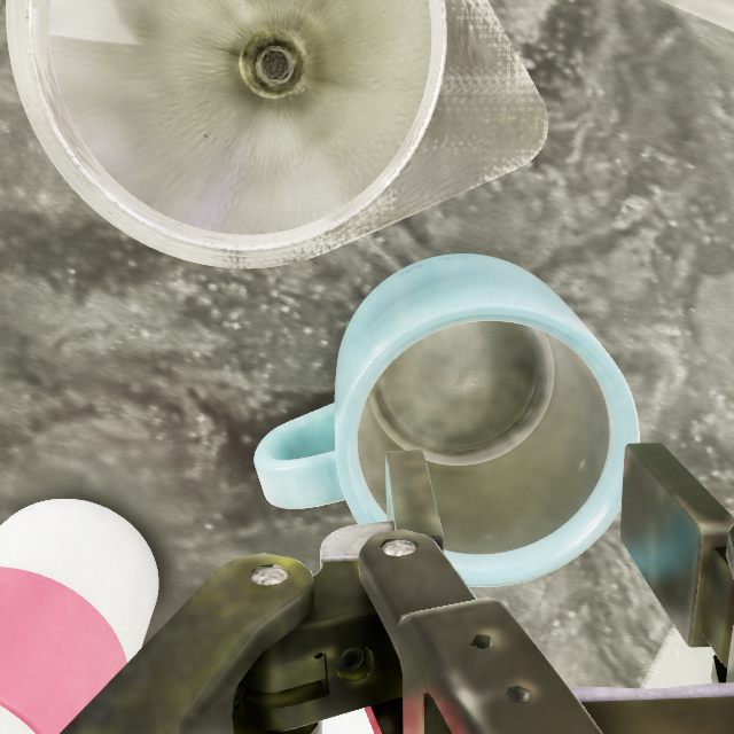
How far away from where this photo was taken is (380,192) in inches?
8.22

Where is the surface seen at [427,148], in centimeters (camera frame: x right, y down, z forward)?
(1.5, -5.4, 20.6)

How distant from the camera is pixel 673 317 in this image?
11.91 inches

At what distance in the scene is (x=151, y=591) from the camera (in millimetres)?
316

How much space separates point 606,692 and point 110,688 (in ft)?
0.180

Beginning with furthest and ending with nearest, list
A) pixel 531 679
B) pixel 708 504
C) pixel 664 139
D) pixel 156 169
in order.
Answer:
pixel 664 139, pixel 156 169, pixel 708 504, pixel 531 679

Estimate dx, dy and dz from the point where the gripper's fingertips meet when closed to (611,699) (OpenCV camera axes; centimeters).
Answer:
(-0.4, 1.3, -7.5)

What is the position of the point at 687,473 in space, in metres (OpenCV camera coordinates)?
(0.057, 0.019, 0.148)

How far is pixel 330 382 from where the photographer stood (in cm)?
31.0

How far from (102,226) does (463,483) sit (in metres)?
0.155

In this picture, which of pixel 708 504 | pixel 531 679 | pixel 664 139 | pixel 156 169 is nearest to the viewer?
pixel 531 679

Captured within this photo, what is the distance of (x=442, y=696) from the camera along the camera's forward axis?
3.43 inches

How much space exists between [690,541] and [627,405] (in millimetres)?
91

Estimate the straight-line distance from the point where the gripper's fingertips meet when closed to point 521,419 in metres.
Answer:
0.137

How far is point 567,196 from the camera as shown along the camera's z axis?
291 mm

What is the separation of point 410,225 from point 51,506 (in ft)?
0.552

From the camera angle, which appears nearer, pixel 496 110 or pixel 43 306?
pixel 496 110

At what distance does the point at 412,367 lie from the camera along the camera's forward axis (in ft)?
0.976

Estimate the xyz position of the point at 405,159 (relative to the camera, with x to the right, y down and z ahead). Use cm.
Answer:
(0.9, -5.1, 20.7)

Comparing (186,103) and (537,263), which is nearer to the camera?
(186,103)

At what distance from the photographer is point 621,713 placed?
90 mm

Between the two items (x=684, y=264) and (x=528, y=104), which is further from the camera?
(x=684, y=264)

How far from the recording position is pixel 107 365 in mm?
308

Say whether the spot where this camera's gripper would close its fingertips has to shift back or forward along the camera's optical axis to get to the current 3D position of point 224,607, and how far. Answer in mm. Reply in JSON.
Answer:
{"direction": "back", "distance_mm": 61}

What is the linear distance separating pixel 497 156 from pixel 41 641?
0.179m

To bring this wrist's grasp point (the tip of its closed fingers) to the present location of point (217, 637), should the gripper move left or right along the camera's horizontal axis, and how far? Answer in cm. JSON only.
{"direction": "left", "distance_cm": 4.9}

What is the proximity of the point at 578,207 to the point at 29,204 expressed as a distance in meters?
0.192
